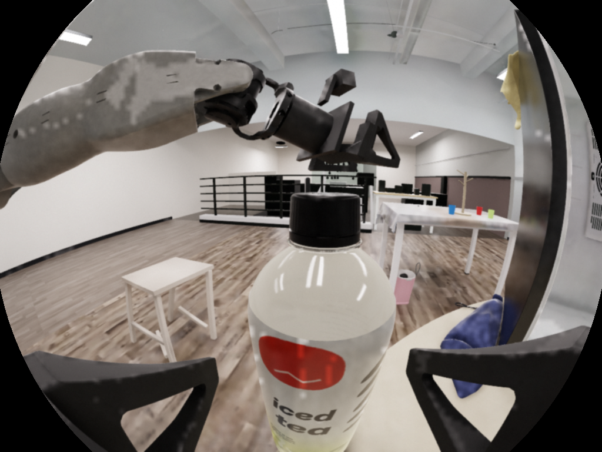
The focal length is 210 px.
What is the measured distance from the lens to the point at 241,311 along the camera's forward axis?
1.489m

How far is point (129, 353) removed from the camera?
0.838 metres

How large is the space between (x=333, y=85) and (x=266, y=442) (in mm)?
1109

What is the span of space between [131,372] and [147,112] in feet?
0.625

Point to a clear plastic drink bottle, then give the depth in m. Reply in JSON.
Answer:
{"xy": [318, 316], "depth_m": 0.067}

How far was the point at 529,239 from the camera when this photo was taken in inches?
7.38

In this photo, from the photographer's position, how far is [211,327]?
1.138 metres

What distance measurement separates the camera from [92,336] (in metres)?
0.830

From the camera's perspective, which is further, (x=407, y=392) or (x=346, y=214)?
(x=407, y=392)

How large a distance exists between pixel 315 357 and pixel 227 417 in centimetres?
103.0

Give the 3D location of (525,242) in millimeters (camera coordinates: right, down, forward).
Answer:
(382, 29, 214)

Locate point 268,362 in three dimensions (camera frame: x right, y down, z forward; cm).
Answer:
(-1.3, 5.7, 7.5)

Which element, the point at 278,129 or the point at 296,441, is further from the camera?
the point at 278,129

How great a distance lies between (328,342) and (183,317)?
1670 mm

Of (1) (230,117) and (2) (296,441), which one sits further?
(1) (230,117)

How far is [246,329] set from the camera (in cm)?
127.7

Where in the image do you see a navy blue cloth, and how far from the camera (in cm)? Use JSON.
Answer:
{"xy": [478, 335], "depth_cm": 20.6}

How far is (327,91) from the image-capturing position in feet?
0.768

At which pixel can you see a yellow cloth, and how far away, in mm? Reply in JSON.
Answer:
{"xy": [517, 126], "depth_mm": 205}

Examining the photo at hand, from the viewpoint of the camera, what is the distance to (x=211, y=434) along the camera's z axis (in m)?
0.521
